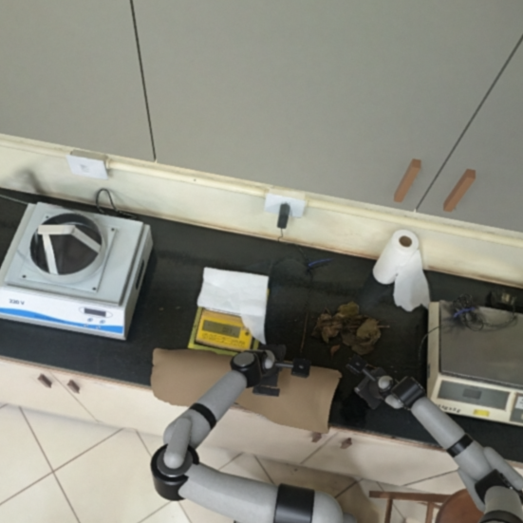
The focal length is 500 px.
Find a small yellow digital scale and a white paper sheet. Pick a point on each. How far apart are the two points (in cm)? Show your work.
Small yellow digital scale: pixel (219, 326), depth ≈ 149.2 cm
White paper sheet: pixel (240, 296), depth ≈ 148.9 cm
Difference across the image ≈ 10.8 cm
Depth difference = 149.2 - 148.9 = 0.3 cm
Distance = sqrt(difference across the image^2 + depth difference^2) = sqrt(10.8^2 + 0.3^2) = 10.8 cm
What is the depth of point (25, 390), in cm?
191.0
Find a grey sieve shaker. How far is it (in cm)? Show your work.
Location: (63, 250)
Opposite edges: (5, 257), (141, 283)
Size in pixels = sqrt((141 - 5)^2 + (283 - 257)^2) = 138 px
True size ≈ 40.2 cm
Distance from the camera = focal length * true size / size in pixels = 500 * 40.2 / 138 = 145.7 cm
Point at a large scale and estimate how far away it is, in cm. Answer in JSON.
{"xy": [484, 395], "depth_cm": 142.0}
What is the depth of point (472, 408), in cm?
143.1
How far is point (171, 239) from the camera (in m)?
1.647
